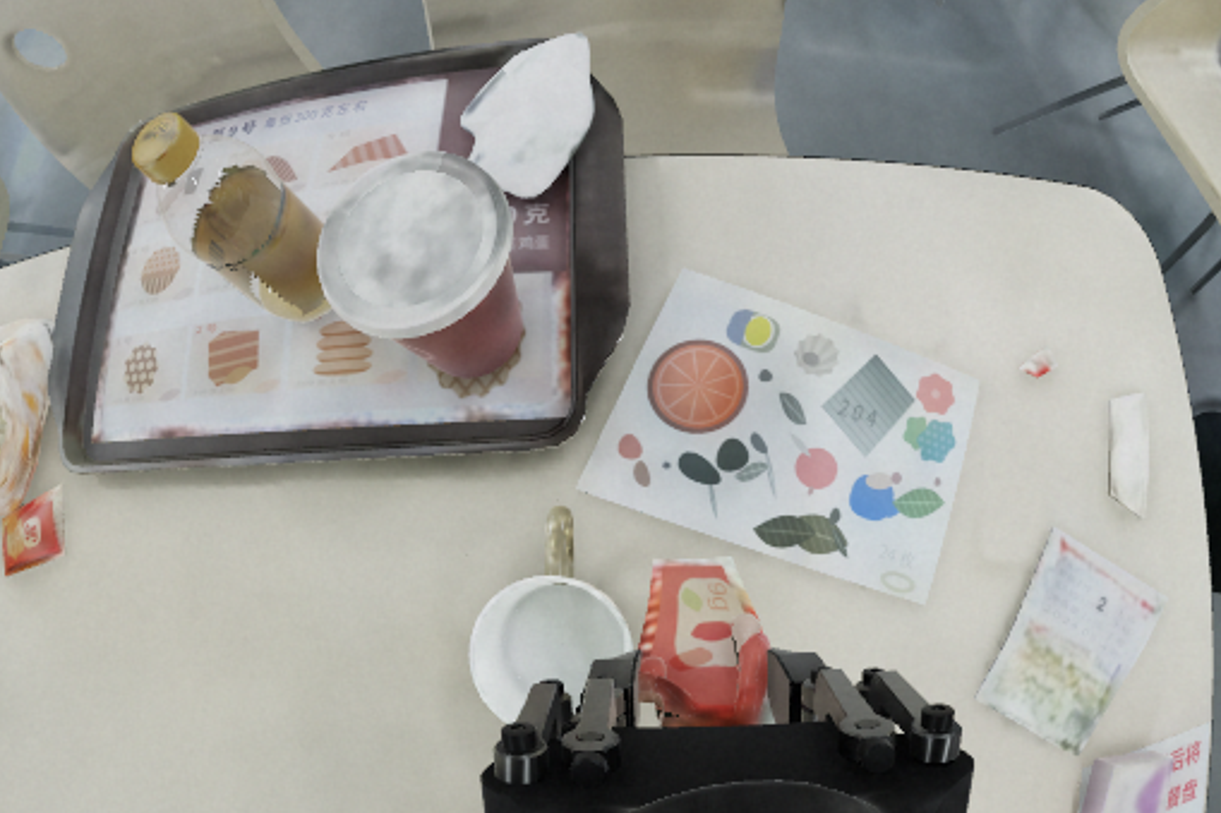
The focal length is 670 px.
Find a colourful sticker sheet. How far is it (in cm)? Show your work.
Position in the image: (783, 428)
Opposite edges: (629, 379), (956, 488)
Span in the image = √((956 − 629)² + (488 − 379)²) = 345 px
Physical span ≈ 21.0 cm
Depth = focal length × physical span ÷ span in the image = 670 × 21.0 ÷ 345 = 40.8 cm
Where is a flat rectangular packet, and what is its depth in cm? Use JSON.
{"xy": [1090, 612], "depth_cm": 37.3}
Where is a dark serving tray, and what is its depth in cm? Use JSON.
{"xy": [608, 322], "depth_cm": 37.2}
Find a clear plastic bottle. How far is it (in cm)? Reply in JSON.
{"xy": [245, 197], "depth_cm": 25.4}
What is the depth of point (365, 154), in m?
0.401
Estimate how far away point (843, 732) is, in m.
0.115
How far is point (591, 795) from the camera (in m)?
0.104
